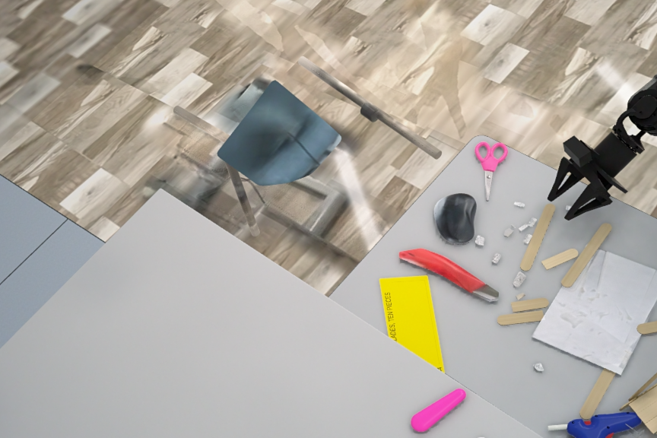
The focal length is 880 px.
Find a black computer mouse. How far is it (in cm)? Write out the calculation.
Pixel: (449, 224)
Edges: (435, 218), (474, 218)
Size in pixels = 474 - 435 = 39 px
Real size ≈ 7.0 cm
Depth = focal length · real size / size in pixels = 880 · 7.0 / 39 = 157.9 cm
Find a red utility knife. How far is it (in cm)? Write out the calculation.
Pixel: (485, 290)
Edges: (407, 250), (498, 295)
Size in pixels = √((498 - 407)² + (295 - 250)²) = 102 px
Real size ≈ 18.2 cm
Depth = focal length · real size / size in pixels = 880 · 18.2 / 102 = 157.0 cm
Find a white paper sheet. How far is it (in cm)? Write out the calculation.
Pixel: (616, 287)
Edges: (562, 286), (638, 324)
Size in pixels = √((638 - 562)² + (324 - 286)²) = 85 px
Real size ≈ 13.6 cm
Depth = focal length · real size / size in pixels = 880 · 13.6 / 85 = 140.8 cm
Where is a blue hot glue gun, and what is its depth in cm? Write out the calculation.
Pixel: (601, 426)
Edges: (561, 425), (639, 425)
Size in pixels = 639 - 561 = 78 px
Real size ≈ 11.4 cm
Depth = focal length · real size / size in pixels = 880 · 11.4 / 78 = 128.6 cm
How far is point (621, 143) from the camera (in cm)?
143.7
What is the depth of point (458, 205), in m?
1.587
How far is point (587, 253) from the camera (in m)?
1.522
